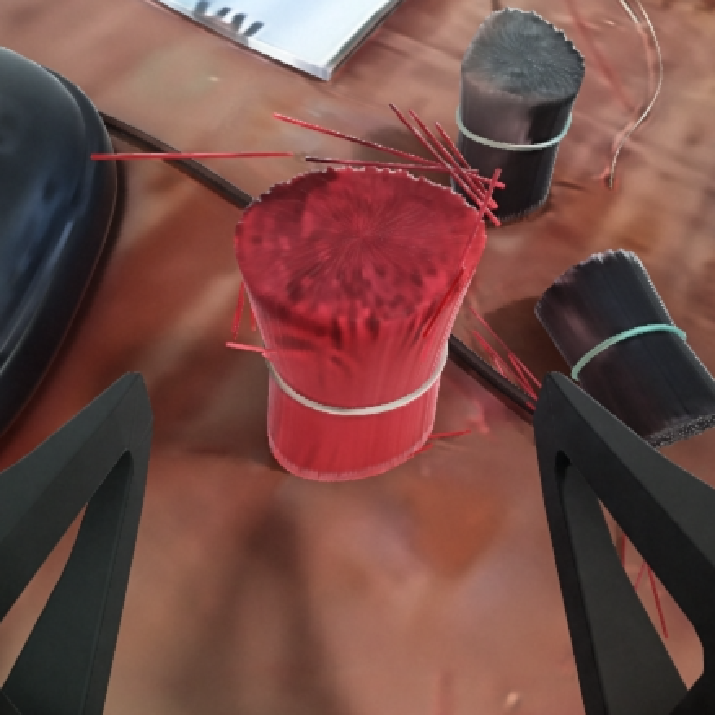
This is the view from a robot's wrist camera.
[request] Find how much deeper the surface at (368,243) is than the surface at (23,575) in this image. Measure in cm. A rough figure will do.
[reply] Around 6cm deeper.
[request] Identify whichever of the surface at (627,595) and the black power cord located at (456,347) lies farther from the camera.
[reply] The black power cord located at (456,347) is farther.
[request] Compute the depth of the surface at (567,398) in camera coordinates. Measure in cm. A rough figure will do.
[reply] It's about 12cm away.
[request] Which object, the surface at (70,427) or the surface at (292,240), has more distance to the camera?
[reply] The surface at (292,240) is deeper.
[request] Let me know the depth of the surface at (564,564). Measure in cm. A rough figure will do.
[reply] I'd estimate 12cm.
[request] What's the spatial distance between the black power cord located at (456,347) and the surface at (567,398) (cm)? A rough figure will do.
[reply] My estimate is 12cm.
